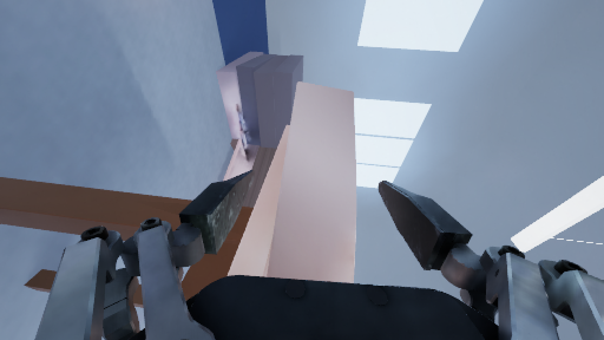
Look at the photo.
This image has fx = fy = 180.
| further back: pixel (329, 237) or pixel (234, 303) | Pixel (329, 237). |
| sensor-to-pixel (304, 194) distance | 12.0 cm. |
| more remote of pixel (455, 305) and pixel (205, 227) | Pixel (205, 227). |
| pixel (294, 181) z-depth | 12.3 cm. |
| est. distance pixel (294, 181) to pixel (234, 303) | 8.7 cm. |
| pixel (301, 248) depth | 11.1 cm. |
| range pixel (205, 227) to pixel (329, 237) | 7.0 cm. |
